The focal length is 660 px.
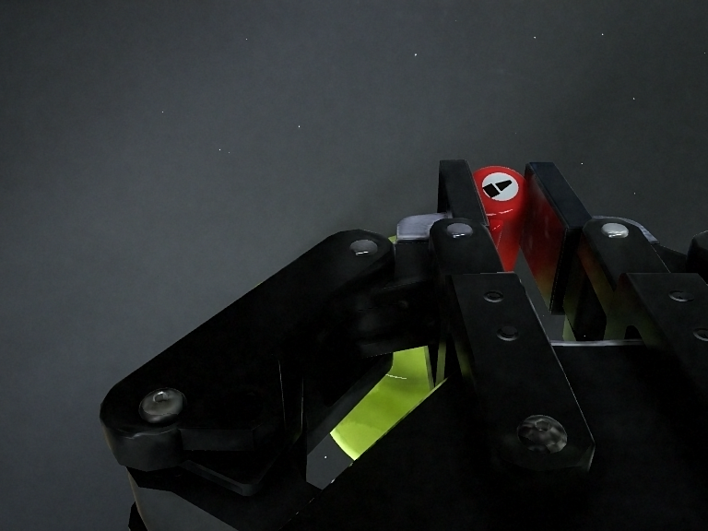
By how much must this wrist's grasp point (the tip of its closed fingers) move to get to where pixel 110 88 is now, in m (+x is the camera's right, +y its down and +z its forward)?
(-0.154, -0.069, 0.158)

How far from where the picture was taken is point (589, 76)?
12.31 inches

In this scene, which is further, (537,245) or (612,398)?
(537,245)

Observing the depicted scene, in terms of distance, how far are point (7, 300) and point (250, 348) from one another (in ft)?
1.02

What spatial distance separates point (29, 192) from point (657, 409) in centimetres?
33.2

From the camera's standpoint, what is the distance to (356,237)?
0.12 metres

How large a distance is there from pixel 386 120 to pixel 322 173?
41 millimetres

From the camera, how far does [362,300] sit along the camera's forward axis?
0.11 metres

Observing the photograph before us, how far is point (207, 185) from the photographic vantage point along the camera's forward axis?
333 mm

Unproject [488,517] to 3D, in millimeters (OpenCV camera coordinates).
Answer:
(14, 27, 69)

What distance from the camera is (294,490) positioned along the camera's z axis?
0.08 metres

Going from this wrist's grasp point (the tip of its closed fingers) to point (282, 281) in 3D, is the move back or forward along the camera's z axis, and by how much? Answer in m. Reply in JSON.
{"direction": "back", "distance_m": 0.059}

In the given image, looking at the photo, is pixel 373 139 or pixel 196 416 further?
pixel 373 139

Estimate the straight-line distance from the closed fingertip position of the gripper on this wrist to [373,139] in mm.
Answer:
166

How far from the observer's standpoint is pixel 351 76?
31.8 centimetres

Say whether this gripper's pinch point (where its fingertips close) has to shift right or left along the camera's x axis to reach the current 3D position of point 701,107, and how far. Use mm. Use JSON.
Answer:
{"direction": "right", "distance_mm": 133}

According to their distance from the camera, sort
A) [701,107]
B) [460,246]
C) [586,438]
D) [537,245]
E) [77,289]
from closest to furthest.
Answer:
1. [586,438]
2. [460,246]
3. [537,245]
4. [701,107]
5. [77,289]

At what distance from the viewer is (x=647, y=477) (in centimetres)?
7.3

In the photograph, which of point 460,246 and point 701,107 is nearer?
point 460,246

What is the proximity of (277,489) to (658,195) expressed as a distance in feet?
0.98

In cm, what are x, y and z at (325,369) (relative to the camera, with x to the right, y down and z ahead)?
(-0.5, 1.9, 12.1)

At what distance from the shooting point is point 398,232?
0.437 ft

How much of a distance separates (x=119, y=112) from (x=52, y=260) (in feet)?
0.28

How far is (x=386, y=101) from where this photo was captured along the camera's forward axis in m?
0.32

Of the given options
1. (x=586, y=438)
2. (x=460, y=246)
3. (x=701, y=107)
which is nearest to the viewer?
(x=586, y=438)

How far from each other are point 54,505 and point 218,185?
210 millimetres

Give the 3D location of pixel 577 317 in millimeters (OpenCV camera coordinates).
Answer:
(44, 10, 128)
